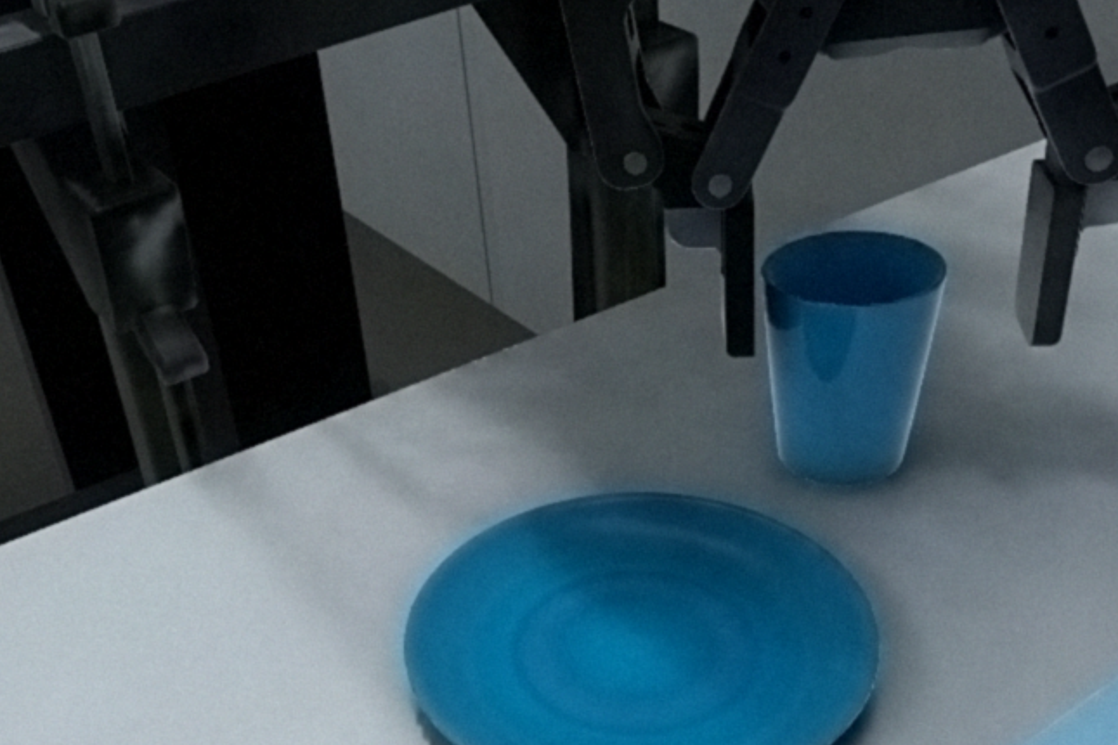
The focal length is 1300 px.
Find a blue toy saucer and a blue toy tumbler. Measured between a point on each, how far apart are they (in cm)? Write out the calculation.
Blue toy saucer: at (654, 626), depth ≈ 28.5 cm
Blue toy tumbler: at (884, 312), depth ≈ 28.9 cm
Difference in the image plane ≈ 8.7 cm
Depth difference = 28.9 - 28.5 = 0.4 cm
Total distance = sqrt(difference in the image plane^2 + depth difference^2) = sqrt(8.7^2 + 0.4^2) = 8.7 cm
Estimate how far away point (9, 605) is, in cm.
33.3
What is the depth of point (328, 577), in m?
0.323
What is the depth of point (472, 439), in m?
0.367
